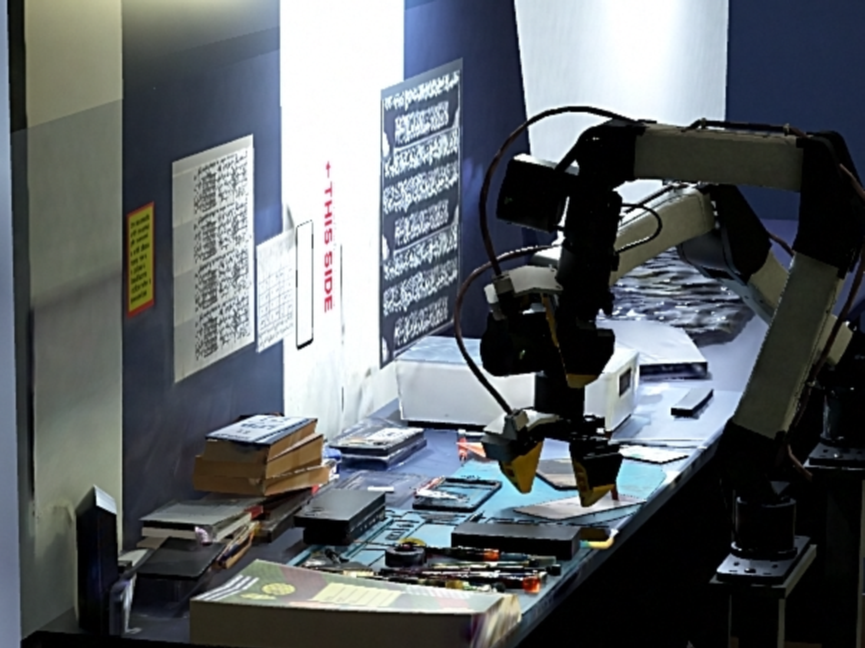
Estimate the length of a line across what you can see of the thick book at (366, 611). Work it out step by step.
True size ≈ 32.9 cm
Edges: (189, 599), (517, 623)
Size in the image = √((517 - 189)² + (623 - 599)²) = 329 px
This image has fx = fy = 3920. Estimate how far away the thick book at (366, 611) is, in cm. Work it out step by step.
Depth = focal length × true size / size in the image = 3920 × 32.9 / 329 = 392.0 cm
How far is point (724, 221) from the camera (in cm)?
445.6
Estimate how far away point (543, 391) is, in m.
4.38
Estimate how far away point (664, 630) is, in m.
5.78
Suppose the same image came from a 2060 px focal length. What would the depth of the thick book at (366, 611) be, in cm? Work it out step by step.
Depth = focal length × true size / size in the image = 2060 × 32.9 / 329 = 206.0 cm
